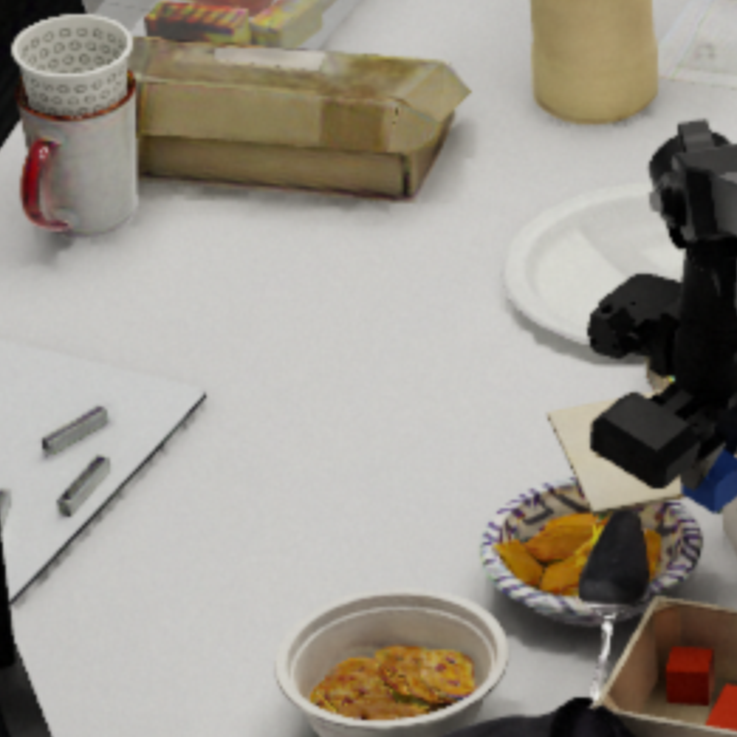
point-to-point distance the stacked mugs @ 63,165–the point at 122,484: 0.3 meters.
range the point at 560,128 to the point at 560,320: 0.3 meters.
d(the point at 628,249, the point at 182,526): 0.4 meters.
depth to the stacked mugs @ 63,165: 5.1 meters.
